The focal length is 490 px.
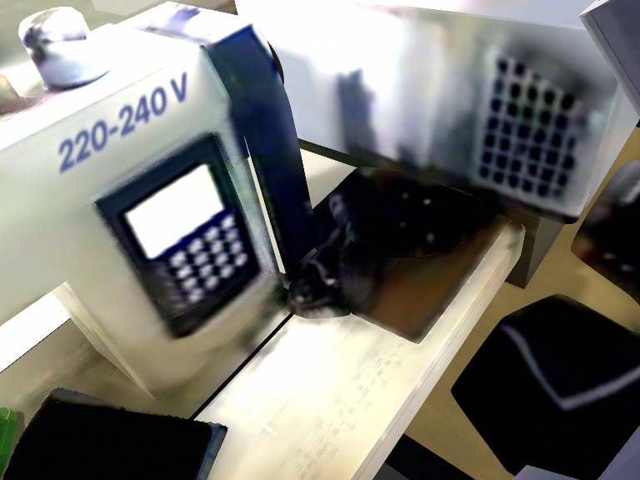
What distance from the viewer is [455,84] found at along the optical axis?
0.477m

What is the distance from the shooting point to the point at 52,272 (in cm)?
29.2

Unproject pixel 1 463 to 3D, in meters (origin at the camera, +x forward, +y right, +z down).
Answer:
(0.379, -0.244, 0.171)

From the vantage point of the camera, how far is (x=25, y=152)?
10.40 inches

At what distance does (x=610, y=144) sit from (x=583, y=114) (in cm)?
9.0

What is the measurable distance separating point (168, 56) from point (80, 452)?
299 millimetres

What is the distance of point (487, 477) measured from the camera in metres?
0.974

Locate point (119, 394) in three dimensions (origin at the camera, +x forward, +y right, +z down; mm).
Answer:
(419, -170, 131)

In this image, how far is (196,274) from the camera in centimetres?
37.7

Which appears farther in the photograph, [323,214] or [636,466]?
[323,214]

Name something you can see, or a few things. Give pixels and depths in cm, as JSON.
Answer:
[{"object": "flat brown panel", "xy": [414, 281], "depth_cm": 46.1}]

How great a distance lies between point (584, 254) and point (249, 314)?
0.431 meters

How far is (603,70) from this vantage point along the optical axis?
387mm

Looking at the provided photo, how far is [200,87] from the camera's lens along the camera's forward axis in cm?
32.7

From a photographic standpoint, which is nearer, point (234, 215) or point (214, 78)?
point (214, 78)

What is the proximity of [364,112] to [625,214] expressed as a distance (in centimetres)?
37.2

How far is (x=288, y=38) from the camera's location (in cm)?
57.8

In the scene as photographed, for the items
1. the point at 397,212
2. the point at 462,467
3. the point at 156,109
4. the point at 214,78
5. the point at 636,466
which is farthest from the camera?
the point at 462,467
